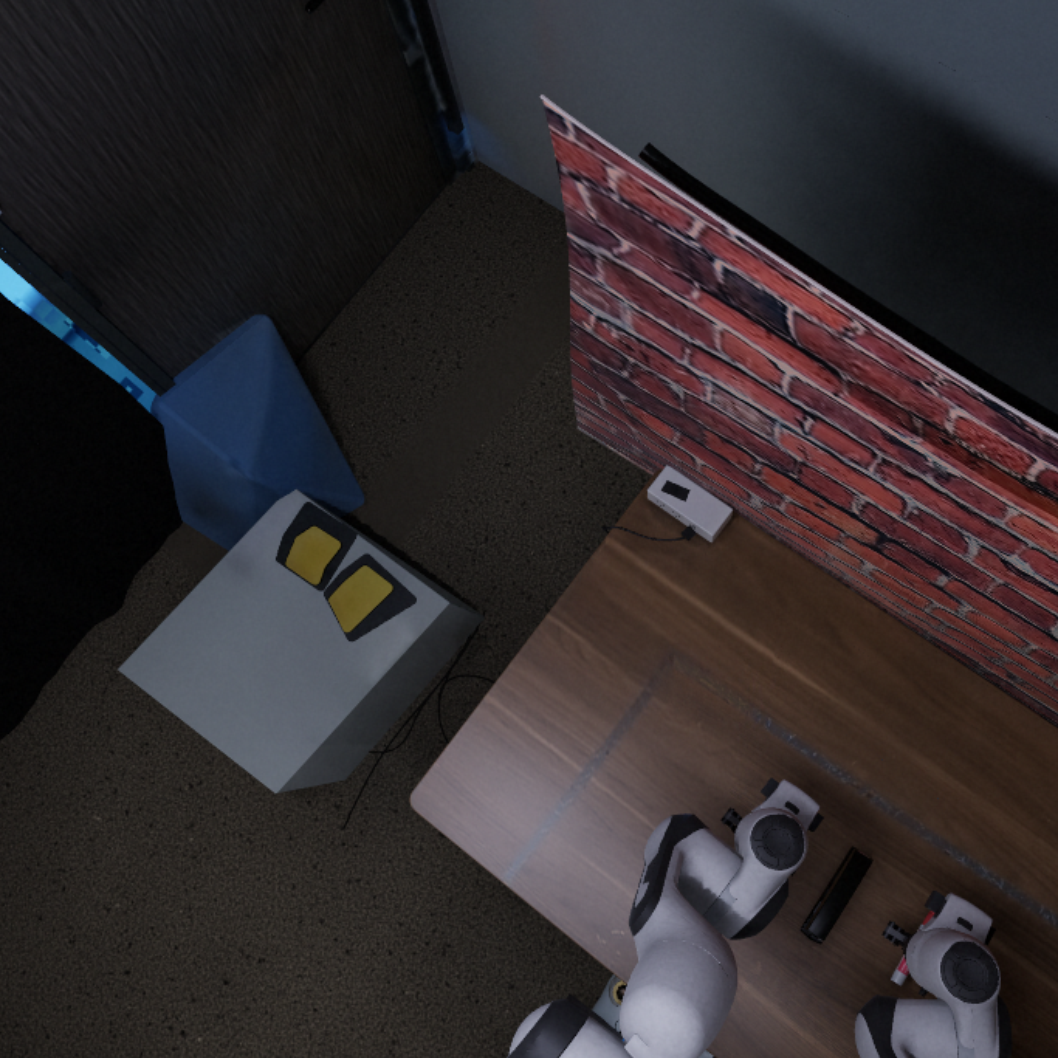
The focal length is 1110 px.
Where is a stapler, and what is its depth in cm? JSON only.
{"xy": [831, 897], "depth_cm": 169.2}
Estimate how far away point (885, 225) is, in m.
2.192
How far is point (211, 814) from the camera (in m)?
2.753
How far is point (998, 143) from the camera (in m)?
1.807
